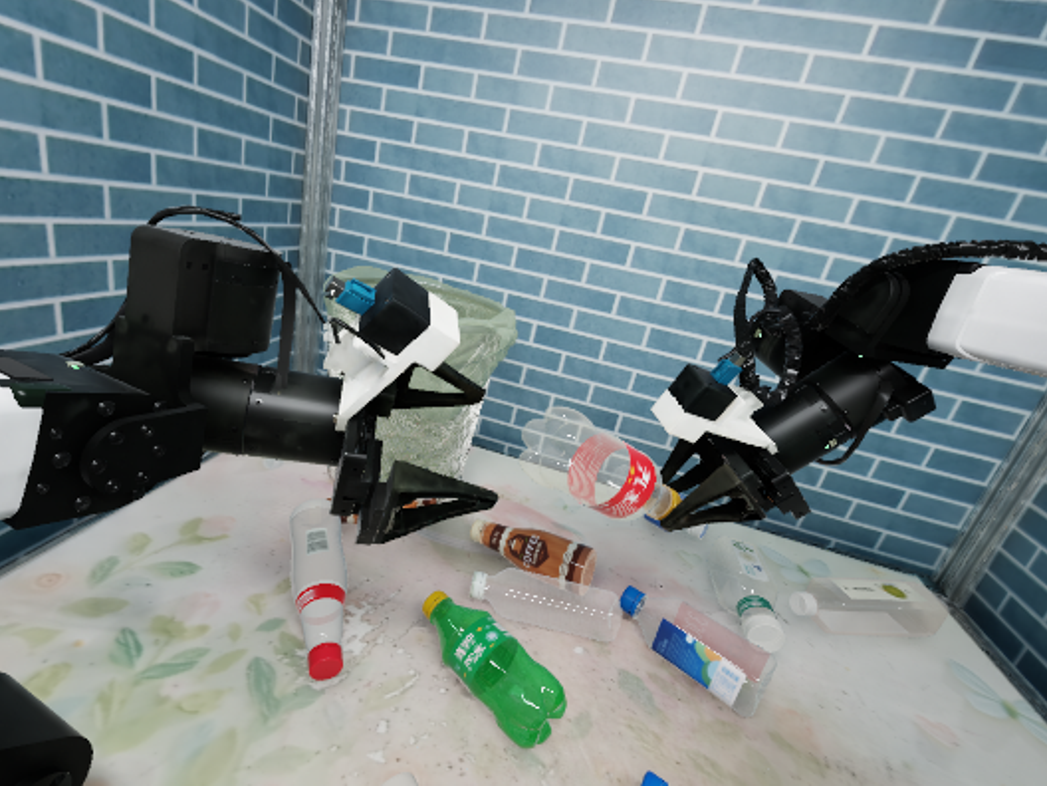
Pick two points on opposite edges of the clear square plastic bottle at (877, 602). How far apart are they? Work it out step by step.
Real span ≈ 7.2 cm
Edges: (877, 579), (877, 637)
Span in pixels = 637 - 579 = 58 px
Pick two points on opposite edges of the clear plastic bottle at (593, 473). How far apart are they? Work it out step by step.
Real span ≈ 5.8 cm
Edges: (579, 504), (613, 434)
Span in pixels = √((613 - 579)² + (504 - 434)²) = 78 px
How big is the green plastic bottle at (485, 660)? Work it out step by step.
Real span ≈ 14.6 cm
Edges: (434, 609), (551, 726)
Span in pixels = √((551 - 434)² + (726 - 609)²) = 165 px
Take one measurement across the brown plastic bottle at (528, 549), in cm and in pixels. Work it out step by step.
Real span ≈ 14.8 cm
Edges: (480, 537), (594, 565)
Span in pixels = √((594 - 480)² + (565 - 537)²) = 117 px
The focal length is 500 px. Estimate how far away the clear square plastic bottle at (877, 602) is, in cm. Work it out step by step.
Distance from the camera = focal length · real span / span in pixels = 500 · 7.2 / 58 = 62.1 cm
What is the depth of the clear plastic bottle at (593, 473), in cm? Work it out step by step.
Distance from the camera = focal length · real span / span in pixels = 500 · 5.8 / 78 = 37.2 cm
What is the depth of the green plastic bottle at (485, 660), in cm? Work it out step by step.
Distance from the camera = focal length · real span / span in pixels = 500 · 14.6 / 165 = 44.2 cm
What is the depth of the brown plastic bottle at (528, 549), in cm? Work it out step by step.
Distance from the camera = focal length · real span / span in pixels = 500 · 14.8 / 117 = 63.2 cm
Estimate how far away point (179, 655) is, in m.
0.45
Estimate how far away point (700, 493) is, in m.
0.40
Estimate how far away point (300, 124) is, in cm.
84.0
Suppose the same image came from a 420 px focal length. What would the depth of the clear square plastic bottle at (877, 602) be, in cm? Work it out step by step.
Distance from the camera = focal length · real span / span in pixels = 420 · 7.2 / 58 = 52.1 cm
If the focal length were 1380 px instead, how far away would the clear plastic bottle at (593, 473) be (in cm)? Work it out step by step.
Distance from the camera = focal length · real span / span in pixels = 1380 · 5.8 / 78 = 102.6 cm
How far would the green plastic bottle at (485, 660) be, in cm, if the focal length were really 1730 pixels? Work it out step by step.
Distance from the camera = focal length · real span / span in pixels = 1730 · 14.6 / 165 = 153.1 cm
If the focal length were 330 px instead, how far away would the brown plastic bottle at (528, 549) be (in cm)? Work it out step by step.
Distance from the camera = focal length · real span / span in pixels = 330 · 14.8 / 117 = 41.7 cm
